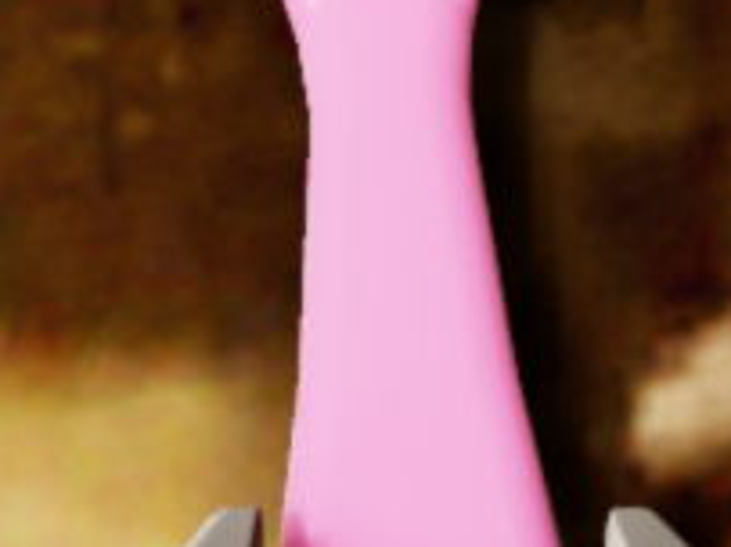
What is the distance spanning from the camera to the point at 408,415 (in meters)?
0.12

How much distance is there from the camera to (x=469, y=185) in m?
0.13

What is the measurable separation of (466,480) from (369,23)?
0.125 feet

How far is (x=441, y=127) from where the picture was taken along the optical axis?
132 mm

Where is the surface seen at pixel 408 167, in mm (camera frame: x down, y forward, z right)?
(-8, 131, 3)

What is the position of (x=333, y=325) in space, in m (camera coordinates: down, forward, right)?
(0.004, 0.126, -0.002)

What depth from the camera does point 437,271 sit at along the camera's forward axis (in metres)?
0.13

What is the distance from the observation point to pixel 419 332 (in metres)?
0.12

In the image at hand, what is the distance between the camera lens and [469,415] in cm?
12.2

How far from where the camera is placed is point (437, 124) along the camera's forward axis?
133 millimetres

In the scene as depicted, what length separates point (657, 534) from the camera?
11.1 cm

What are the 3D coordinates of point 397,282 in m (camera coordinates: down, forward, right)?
(0.001, 0.127, 0.002)

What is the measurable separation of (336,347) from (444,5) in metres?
0.03

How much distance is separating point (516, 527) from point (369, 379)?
0.01m

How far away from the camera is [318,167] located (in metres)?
0.13
